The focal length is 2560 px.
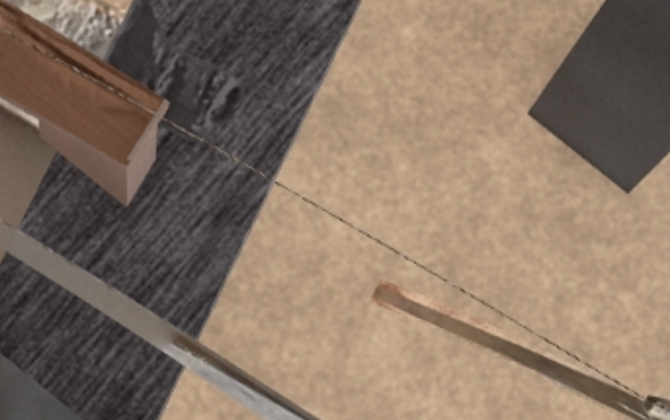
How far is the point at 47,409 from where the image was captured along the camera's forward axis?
66.80 inches

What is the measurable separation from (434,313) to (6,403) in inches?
11.44

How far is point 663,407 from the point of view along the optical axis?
170.3 centimetres

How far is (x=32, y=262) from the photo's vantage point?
1681mm

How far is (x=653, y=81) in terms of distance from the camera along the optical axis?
241.8 centimetres

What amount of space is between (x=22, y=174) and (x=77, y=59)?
0.980m

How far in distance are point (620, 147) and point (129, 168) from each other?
101.3 centimetres

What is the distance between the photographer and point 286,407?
5.501 feet

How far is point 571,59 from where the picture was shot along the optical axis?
99.52 inches

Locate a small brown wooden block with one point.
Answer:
[106, 139]

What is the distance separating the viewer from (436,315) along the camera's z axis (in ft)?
5.659

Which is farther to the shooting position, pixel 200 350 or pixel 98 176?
pixel 98 176

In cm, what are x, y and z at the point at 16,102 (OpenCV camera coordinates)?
(-21.3, -7.2, 171.9)

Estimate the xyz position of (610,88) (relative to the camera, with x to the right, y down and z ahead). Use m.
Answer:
(0.271, -0.119, 2.521)

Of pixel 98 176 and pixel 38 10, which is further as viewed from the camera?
pixel 38 10

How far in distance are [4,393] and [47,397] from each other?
2.8cm

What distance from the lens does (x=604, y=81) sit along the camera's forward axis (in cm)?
251.3
